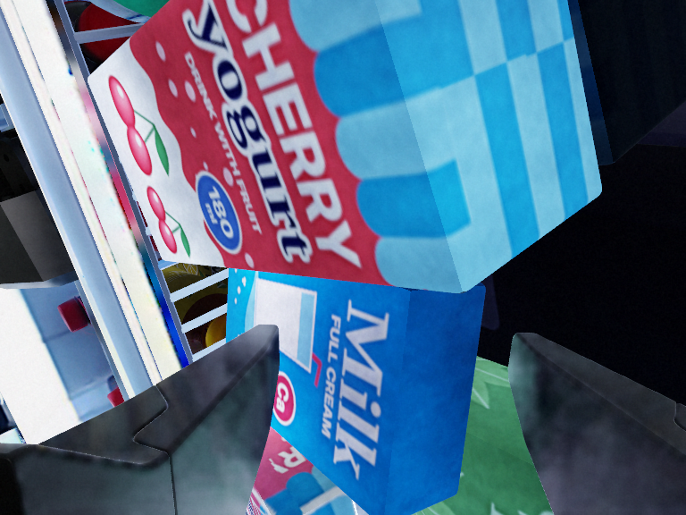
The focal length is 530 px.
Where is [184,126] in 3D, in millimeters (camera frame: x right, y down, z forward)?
(-30, -24, 100)

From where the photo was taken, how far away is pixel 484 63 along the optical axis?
0.207 ft

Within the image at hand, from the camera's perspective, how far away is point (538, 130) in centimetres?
7.1

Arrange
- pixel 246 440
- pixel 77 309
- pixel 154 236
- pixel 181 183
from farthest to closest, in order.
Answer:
1. pixel 77 309
2. pixel 154 236
3. pixel 181 183
4. pixel 246 440

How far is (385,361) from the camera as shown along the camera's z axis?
105 mm

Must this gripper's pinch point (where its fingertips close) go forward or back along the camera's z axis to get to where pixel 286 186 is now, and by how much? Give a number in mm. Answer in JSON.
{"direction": "back", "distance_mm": 27}

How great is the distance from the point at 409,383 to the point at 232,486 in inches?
1.53

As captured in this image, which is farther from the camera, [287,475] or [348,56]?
[287,475]

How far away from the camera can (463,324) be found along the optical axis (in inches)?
4.35

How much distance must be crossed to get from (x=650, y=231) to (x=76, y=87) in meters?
0.127

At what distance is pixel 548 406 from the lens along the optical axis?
89 mm

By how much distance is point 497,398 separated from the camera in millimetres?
129

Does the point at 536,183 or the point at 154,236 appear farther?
the point at 154,236

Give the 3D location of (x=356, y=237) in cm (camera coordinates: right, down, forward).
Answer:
(0.2, -0.3, 7.5)

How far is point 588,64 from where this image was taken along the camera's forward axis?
79 mm

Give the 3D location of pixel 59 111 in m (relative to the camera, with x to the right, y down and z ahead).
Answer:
(-0.064, -0.033, 0.120)

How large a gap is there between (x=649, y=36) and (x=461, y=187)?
0.053 m

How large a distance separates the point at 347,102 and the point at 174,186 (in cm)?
6.5

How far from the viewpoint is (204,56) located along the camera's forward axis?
0.269ft

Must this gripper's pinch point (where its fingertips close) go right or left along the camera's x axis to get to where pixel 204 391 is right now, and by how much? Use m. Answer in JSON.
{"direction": "left", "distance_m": 0.030}

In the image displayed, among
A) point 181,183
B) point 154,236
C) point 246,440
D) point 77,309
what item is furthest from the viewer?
point 77,309

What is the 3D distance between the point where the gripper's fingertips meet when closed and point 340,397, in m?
0.017

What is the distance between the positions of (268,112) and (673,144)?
0.111 m

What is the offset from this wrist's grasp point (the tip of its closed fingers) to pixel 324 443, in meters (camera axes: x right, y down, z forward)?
(-0.015, 0.022, 0.011)

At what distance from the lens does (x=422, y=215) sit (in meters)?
0.062

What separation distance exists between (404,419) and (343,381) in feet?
0.055
